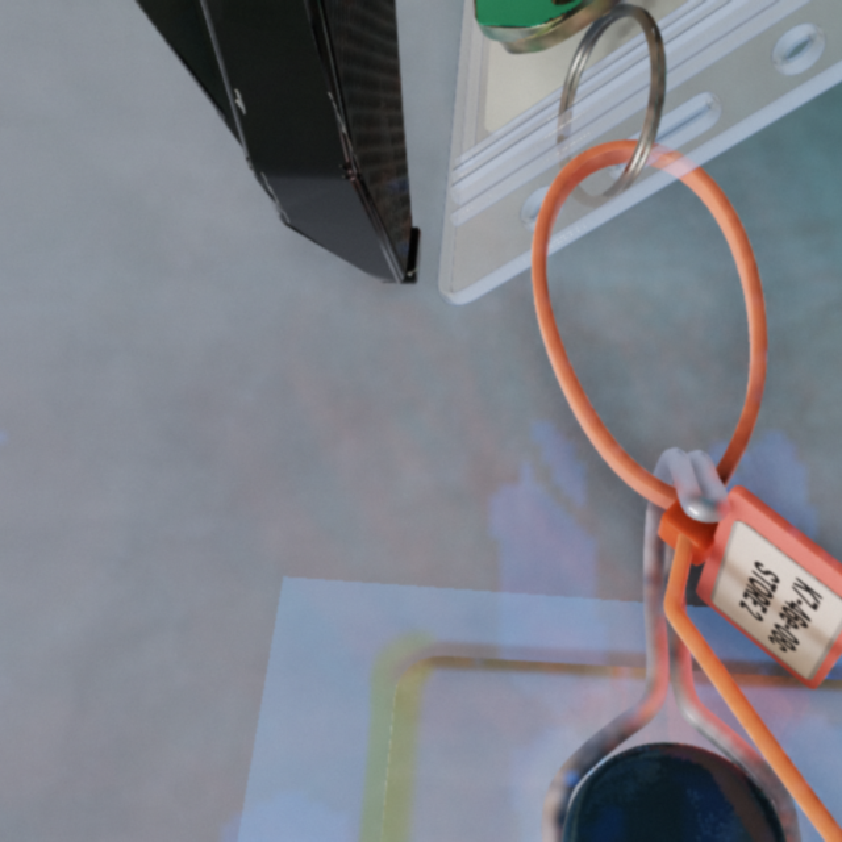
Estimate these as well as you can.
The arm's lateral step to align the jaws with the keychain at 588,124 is 0.2 inches to the left.
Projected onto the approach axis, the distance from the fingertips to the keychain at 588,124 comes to 0.4 inches.
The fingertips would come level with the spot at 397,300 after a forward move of 1.0 inches.
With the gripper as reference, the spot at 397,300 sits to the left.
